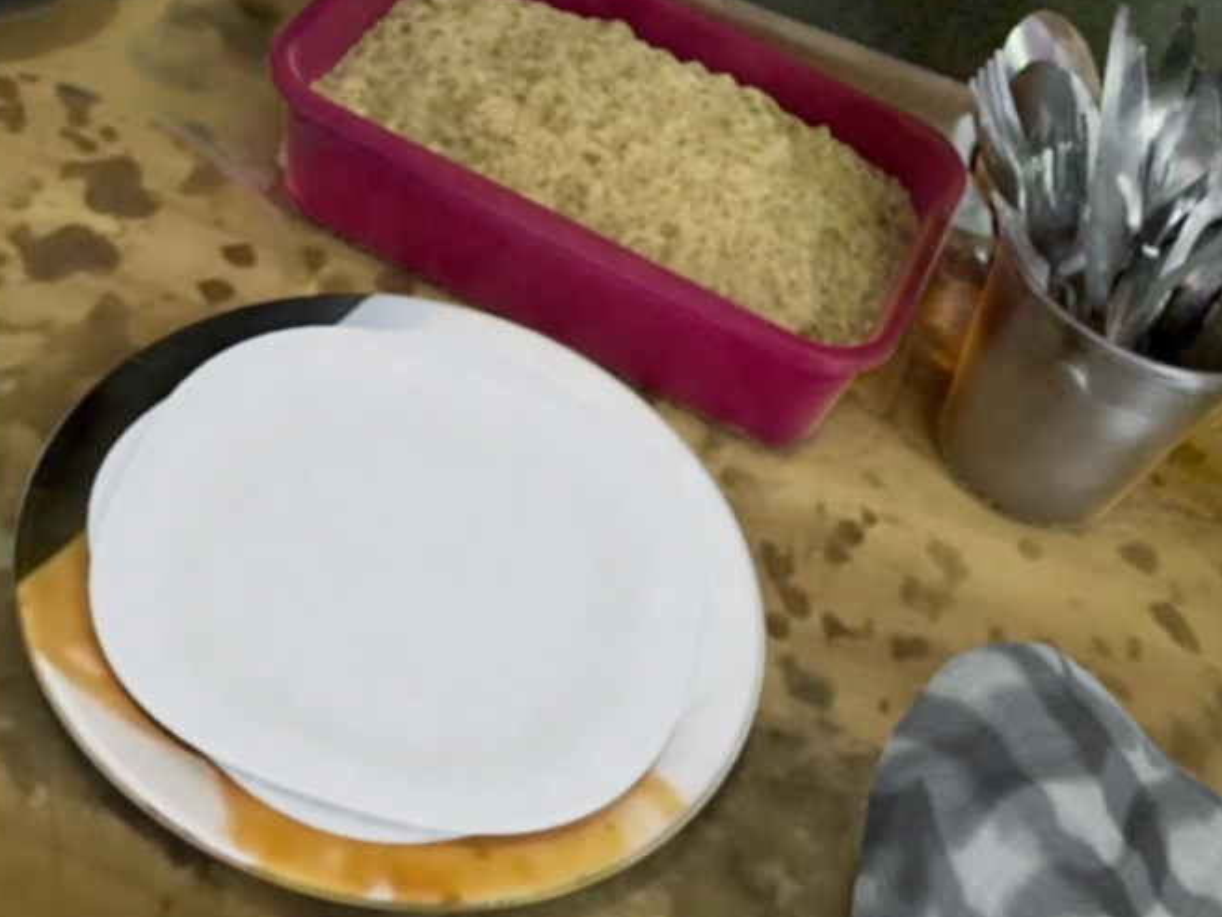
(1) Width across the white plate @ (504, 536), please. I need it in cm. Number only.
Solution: 20.8
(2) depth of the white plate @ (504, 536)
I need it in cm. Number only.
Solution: 68.7
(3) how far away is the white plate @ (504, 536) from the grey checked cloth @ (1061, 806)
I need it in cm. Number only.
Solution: 21.7
